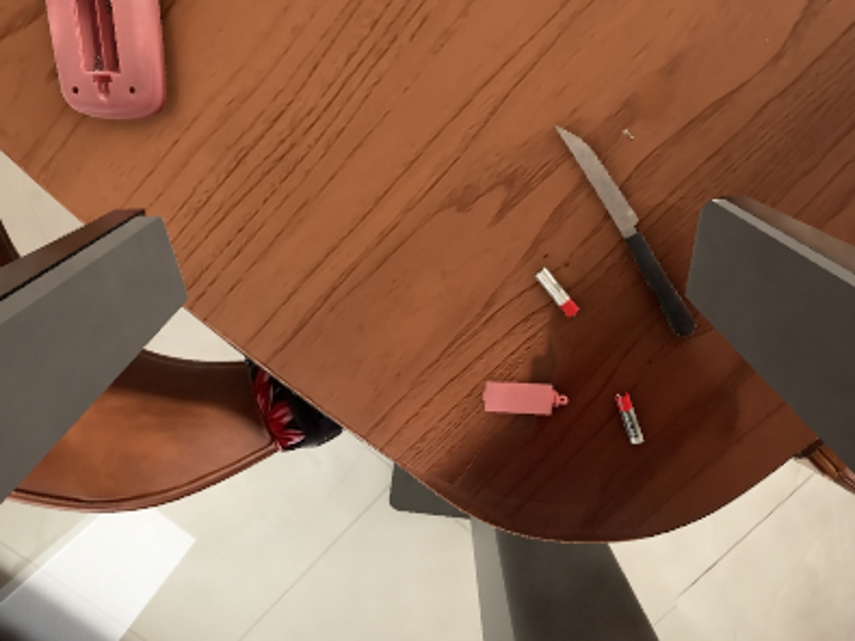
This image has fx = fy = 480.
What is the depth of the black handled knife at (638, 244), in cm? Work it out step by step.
Actual span ≈ 18.0 cm
Endpoints: (574, 134), (690, 334)
Span in pixels = √((690 - 574)² + (334 - 134)²) = 231 px
Distance = focal length × actual span / span in pixels = 480 × 18.0 / 231 = 37.4 cm
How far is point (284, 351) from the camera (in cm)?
38.1
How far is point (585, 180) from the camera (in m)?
0.362
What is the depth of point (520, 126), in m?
0.354
